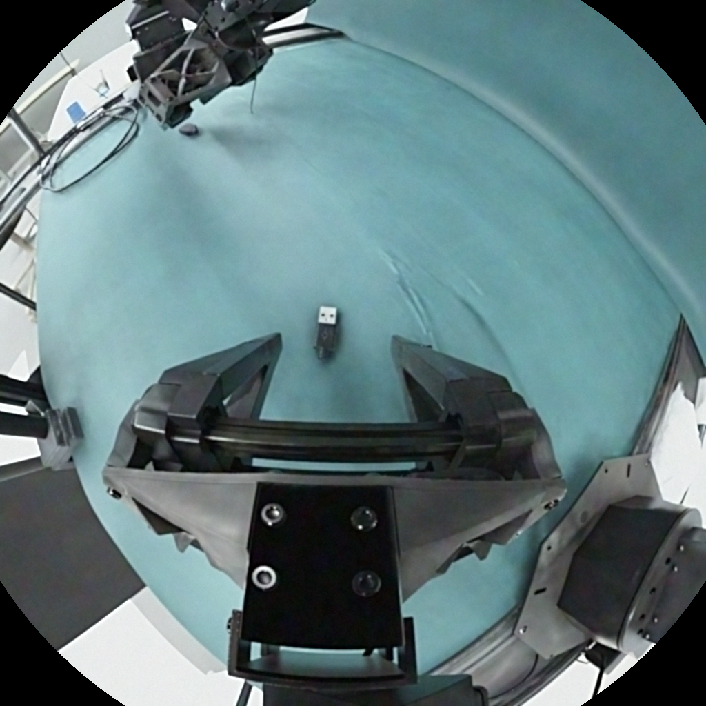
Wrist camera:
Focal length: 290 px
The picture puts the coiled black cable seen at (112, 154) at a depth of 9.4in.
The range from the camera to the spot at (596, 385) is 8.2in.
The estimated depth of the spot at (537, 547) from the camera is 6.7in.
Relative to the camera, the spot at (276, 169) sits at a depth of 9.5in.
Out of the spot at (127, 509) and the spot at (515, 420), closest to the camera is the spot at (515, 420).
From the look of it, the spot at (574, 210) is 10.4in from the camera.
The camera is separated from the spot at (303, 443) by 3.3in.
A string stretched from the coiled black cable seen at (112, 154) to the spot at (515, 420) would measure 20.7in.
